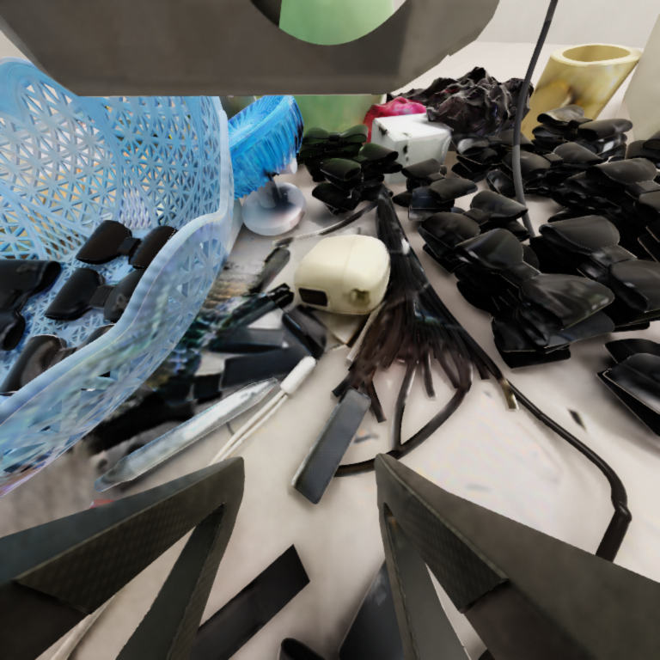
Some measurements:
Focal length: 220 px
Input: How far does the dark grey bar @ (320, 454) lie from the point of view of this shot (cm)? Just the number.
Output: 10.0
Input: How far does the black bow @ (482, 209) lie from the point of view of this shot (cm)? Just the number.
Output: 15.2
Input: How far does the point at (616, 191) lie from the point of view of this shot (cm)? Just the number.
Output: 15.6
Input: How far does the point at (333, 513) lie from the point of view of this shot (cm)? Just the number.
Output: 9.6
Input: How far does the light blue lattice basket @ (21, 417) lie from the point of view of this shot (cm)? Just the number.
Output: 4.2
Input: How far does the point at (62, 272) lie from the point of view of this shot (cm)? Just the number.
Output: 15.7
